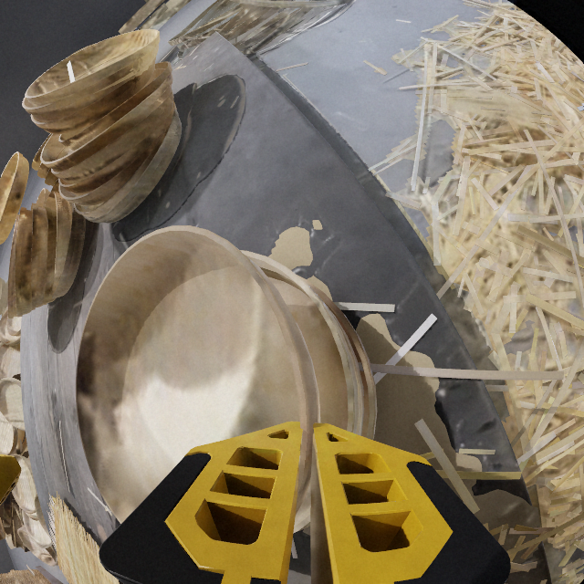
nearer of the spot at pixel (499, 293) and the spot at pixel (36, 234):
the spot at pixel (499, 293)
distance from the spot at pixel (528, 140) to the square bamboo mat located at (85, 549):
71.0 centimeters
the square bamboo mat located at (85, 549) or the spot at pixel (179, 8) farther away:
the spot at pixel (179, 8)
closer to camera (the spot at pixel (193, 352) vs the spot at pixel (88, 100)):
the spot at pixel (193, 352)
